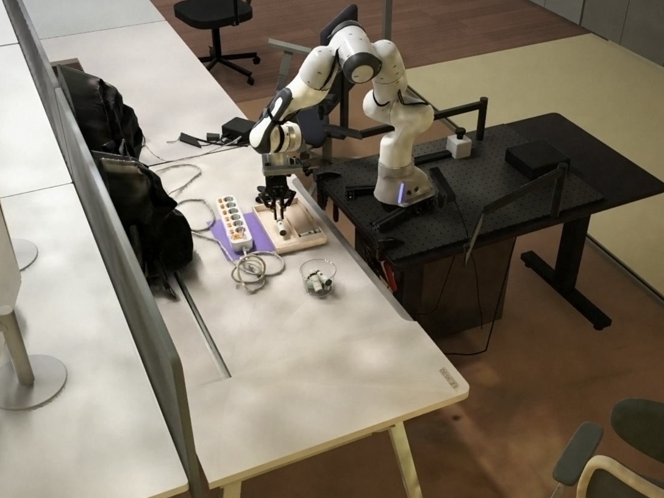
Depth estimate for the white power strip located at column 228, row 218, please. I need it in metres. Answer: Approximately 2.89 meters.
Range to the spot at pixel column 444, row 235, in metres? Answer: Depth: 2.82 meters.
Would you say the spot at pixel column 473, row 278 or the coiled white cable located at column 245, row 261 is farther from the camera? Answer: The spot at pixel column 473, row 278 is further away.
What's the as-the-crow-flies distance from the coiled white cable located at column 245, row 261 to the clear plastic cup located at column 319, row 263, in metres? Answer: Just about 0.24 meters.
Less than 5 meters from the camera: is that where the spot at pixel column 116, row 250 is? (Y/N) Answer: Y.
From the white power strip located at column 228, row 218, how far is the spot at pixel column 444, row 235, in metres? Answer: Roughly 0.76 meters.
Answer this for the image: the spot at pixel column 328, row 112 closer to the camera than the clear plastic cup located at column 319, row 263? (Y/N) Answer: N.
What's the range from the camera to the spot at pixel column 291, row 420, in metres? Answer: It's about 2.16 meters away.
